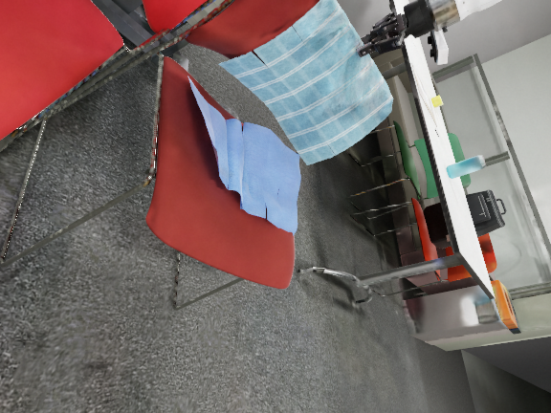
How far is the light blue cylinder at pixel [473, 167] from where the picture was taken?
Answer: 71.2 inches
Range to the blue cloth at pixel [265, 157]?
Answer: 39.2 inches
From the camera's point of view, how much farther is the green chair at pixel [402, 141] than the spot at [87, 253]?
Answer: 62.2 inches
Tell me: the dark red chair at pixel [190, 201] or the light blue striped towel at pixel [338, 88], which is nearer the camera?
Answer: the dark red chair
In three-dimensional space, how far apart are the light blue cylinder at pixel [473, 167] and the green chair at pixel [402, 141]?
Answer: 34.6 inches
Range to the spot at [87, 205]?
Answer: 43.7 inches
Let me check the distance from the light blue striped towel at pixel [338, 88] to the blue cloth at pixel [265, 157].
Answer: 9.6 inches
